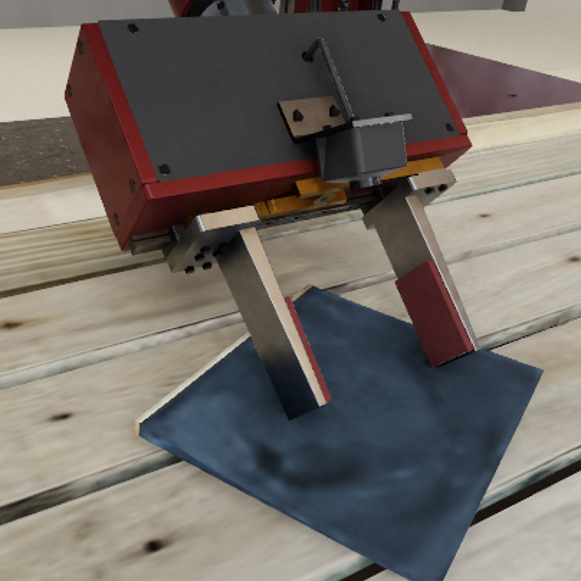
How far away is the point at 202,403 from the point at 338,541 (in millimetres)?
77

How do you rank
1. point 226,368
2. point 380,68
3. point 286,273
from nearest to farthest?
point 226,368 < point 380,68 < point 286,273

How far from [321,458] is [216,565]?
0.197 ft

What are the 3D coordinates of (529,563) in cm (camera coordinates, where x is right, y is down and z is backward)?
(7.5, 8.7, -21.5)

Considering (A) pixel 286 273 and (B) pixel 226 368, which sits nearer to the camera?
(B) pixel 226 368

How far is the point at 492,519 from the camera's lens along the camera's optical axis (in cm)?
22.9

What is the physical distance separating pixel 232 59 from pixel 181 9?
0.05m

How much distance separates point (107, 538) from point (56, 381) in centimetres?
8.7

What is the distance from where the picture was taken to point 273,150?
259 mm

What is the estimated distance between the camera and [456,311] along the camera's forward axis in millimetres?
284

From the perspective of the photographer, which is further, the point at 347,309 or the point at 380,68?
the point at 347,309

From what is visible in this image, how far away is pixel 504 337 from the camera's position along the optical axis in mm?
341

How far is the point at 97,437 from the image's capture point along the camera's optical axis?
24.0 centimetres

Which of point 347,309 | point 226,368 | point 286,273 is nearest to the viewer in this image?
point 226,368

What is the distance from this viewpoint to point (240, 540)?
20.7 cm

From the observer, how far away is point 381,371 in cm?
29.3

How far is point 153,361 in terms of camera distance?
28.5 cm

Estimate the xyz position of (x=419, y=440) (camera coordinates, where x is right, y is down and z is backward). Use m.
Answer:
(0.048, 0.058, -0.257)

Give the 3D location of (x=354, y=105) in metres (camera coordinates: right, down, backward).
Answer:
(0.026, -0.076, -0.288)

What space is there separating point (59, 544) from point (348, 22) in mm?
245

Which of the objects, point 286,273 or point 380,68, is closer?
point 380,68

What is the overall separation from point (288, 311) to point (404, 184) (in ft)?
0.28

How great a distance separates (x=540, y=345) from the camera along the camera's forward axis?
12.86 inches
